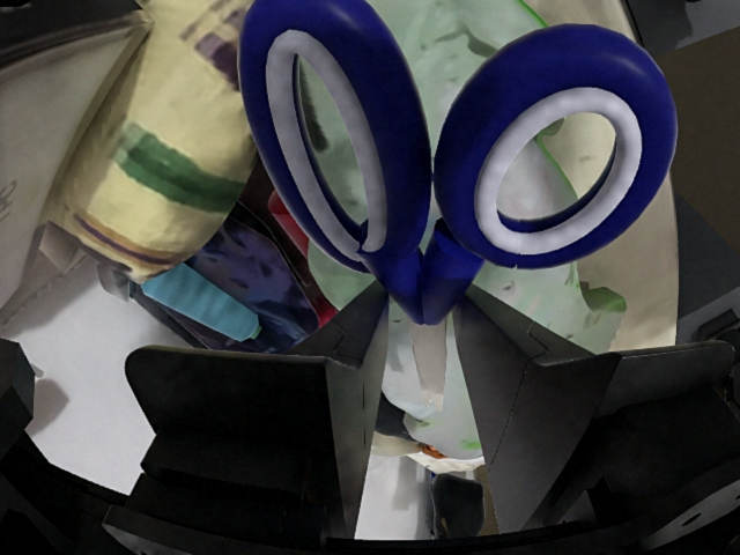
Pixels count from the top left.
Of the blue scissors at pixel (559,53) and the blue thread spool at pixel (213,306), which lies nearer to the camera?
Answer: blue scissors
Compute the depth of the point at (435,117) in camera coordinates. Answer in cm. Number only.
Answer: 15.5
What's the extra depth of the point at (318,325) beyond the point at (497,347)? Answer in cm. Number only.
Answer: 24.0
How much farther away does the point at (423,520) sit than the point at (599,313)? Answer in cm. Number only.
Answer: 34.0
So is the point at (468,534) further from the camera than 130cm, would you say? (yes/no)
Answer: no
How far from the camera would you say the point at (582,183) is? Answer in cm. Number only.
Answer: 24.7
